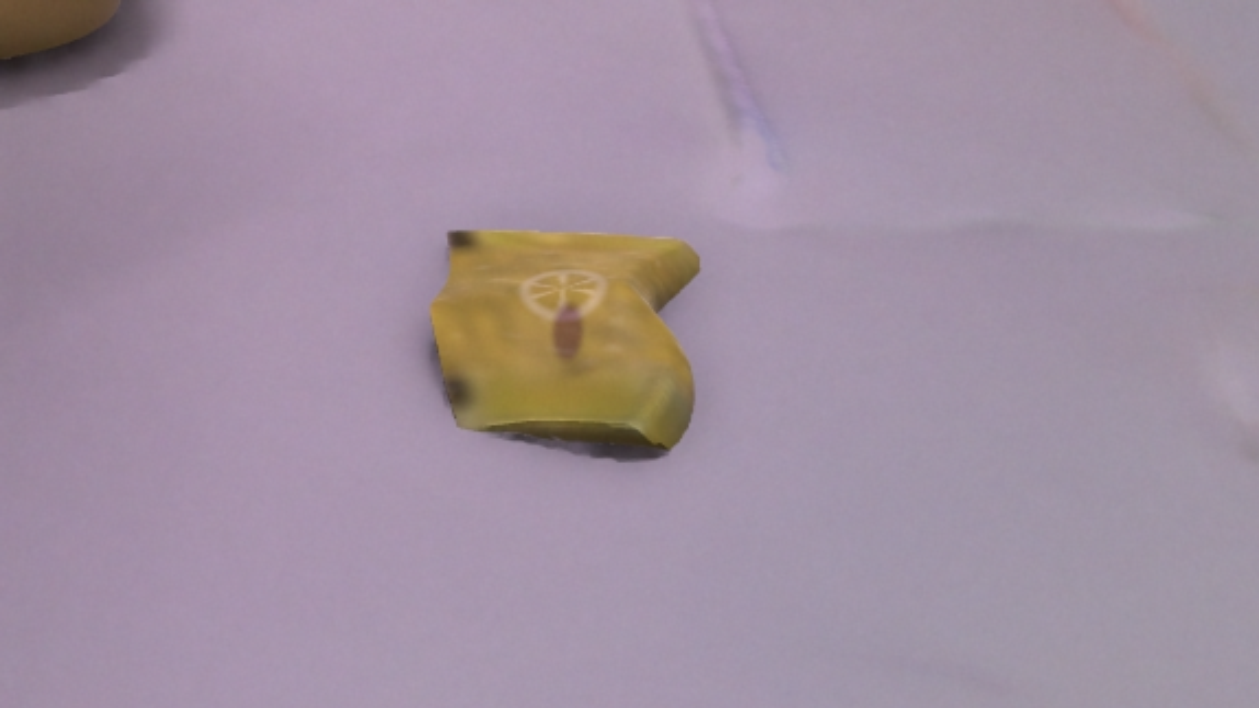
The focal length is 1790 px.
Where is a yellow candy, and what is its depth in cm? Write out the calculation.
Pixel: (516, 329)
Opposite edges: (432, 329), (679, 344)
Span in pixels = sqrt((679 - 432)^2 + (344 - 329)^2) = 247 px
Actual span: about 3.6 cm
Depth = focal length * actual span / span in pixels = 1790 * 3.6 / 247 = 26.1 cm
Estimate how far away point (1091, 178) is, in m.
0.356
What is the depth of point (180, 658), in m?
0.206
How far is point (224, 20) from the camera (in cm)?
35.6
